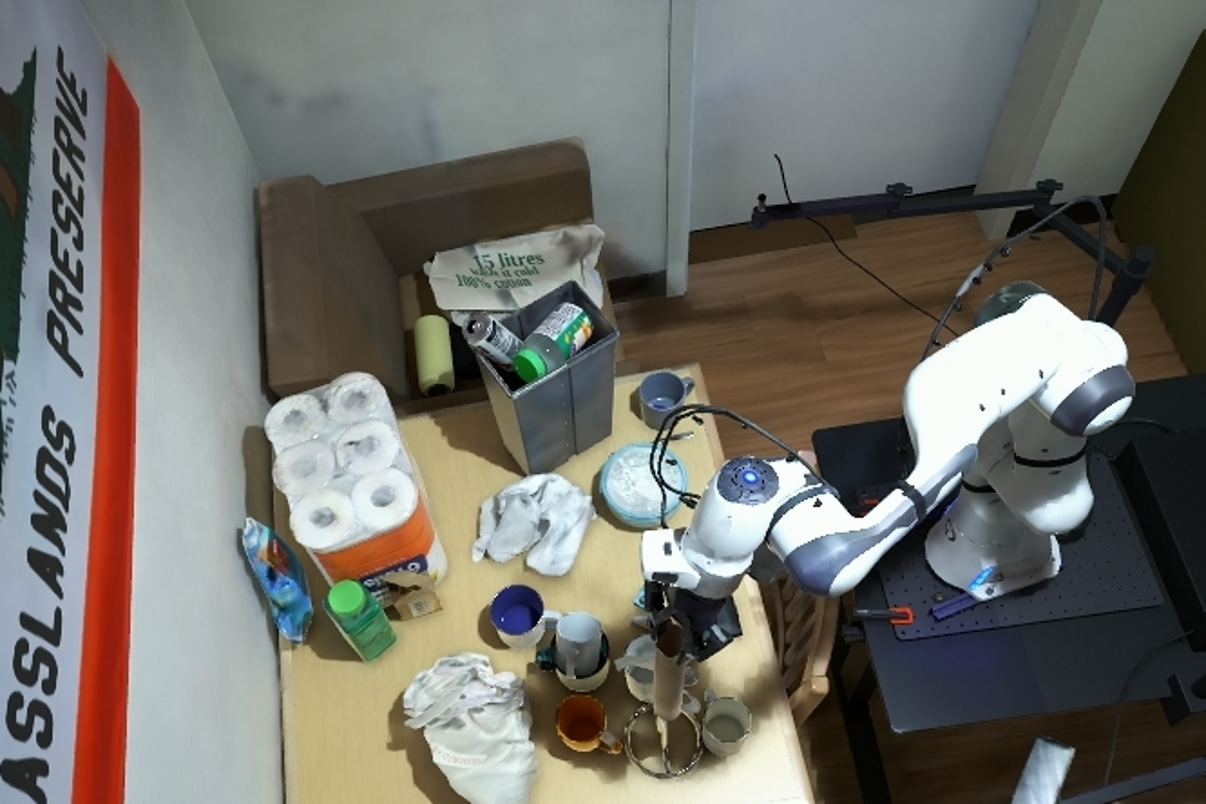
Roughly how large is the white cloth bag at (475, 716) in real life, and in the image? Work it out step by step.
Real span ≈ 26.8 cm
Edges: (435, 662), (530, 790)
Apparent span = √((530 − 435)² + (790 − 662)²) = 159 px
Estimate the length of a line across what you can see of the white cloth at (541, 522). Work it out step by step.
Real span ≈ 20.1 cm
Edges: (481, 511), (585, 530)
Apparent span = √((585 − 481)² + (530 − 511)²) = 106 px
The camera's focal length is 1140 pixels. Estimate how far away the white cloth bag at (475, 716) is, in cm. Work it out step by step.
Depth = focal length × real span / apparent span = 1140 × 26.8 / 159 = 192.2 cm
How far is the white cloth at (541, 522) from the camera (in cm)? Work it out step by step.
Depth = focal length × real span / apparent span = 1140 × 20.1 / 106 = 216.2 cm
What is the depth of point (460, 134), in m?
2.700
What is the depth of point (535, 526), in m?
2.106
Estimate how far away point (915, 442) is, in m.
1.341
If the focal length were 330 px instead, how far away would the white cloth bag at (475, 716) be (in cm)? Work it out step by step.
Depth = focal length × real span / apparent span = 330 × 26.8 / 159 = 55.6 cm
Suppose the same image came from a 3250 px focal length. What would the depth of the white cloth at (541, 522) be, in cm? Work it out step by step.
Depth = focal length × real span / apparent span = 3250 × 20.1 / 106 = 616.3 cm
